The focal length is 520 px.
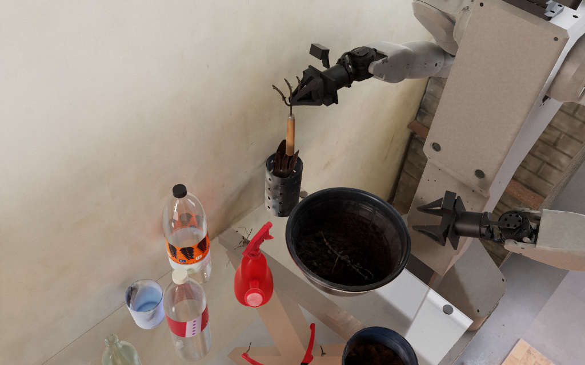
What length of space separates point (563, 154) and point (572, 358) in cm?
92.5

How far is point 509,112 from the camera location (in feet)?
3.476

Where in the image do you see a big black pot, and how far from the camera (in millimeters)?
[381,242], 1440 millimeters

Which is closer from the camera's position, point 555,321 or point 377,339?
point 377,339

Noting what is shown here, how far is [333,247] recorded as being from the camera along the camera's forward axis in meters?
1.416

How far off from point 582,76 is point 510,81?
0.421 ft

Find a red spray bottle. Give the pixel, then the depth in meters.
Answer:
(246, 290), 1.296 meters

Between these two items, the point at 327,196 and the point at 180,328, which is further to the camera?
the point at 327,196

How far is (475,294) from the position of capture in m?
1.868

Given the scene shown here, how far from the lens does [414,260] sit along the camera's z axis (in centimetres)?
168.1

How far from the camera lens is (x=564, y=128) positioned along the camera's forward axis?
5.751 ft

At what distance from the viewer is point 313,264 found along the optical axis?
1.380 meters

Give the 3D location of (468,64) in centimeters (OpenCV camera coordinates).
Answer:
(36.1, -24.3, 106.8)

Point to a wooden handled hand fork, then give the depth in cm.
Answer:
[289, 147], 130.4 cm

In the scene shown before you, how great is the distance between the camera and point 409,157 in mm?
2355

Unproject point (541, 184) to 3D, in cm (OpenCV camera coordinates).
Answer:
(92.3, 0.7, 193.4)

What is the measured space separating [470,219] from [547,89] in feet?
1.005

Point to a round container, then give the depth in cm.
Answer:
[148,299], 132.5 cm

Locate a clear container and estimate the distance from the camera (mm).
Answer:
(183, 300), 1048 mm

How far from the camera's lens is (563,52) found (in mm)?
945

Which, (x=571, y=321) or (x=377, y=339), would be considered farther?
(x=571, y=321)

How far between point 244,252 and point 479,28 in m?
0.695

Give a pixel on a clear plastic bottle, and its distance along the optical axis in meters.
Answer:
[193,241], 1.189 meters
